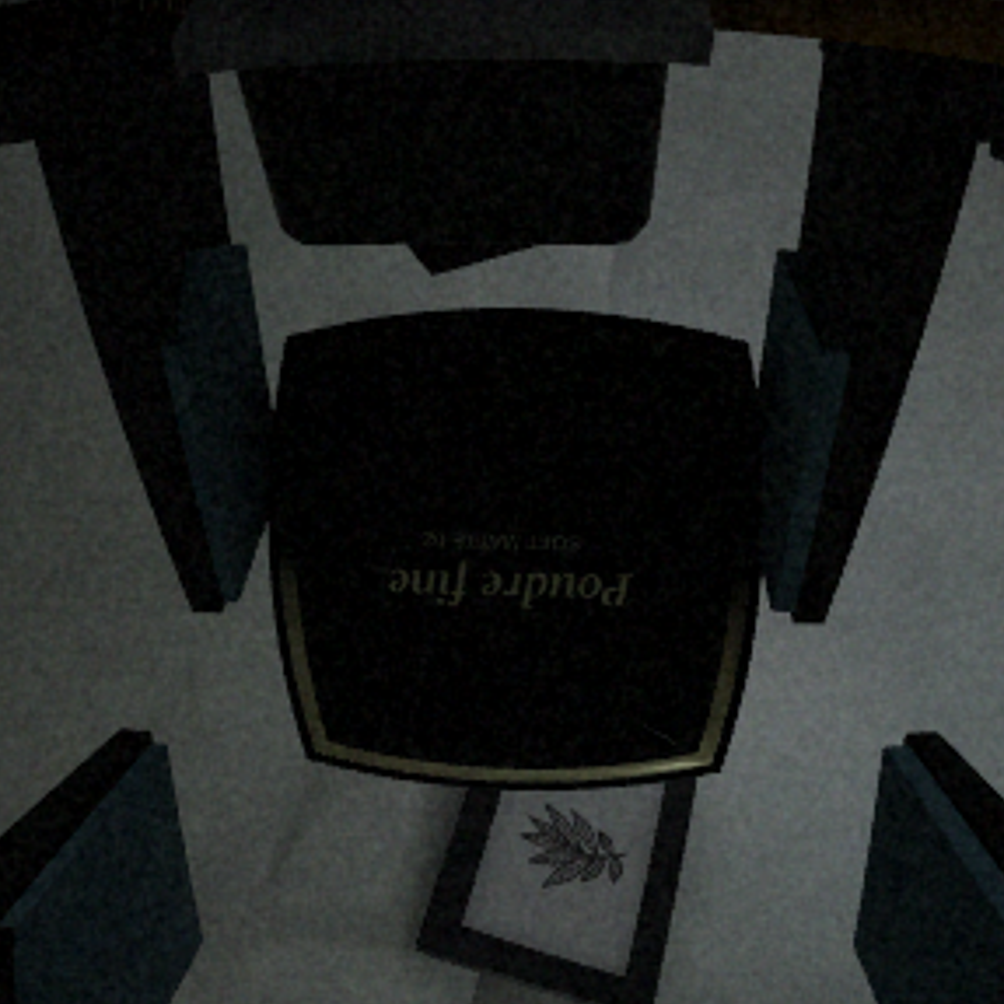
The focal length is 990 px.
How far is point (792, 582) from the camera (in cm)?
12.1
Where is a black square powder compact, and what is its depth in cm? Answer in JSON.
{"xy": [585, 488], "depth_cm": 12.8}
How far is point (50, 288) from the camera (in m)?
0.190
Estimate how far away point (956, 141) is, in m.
0.083
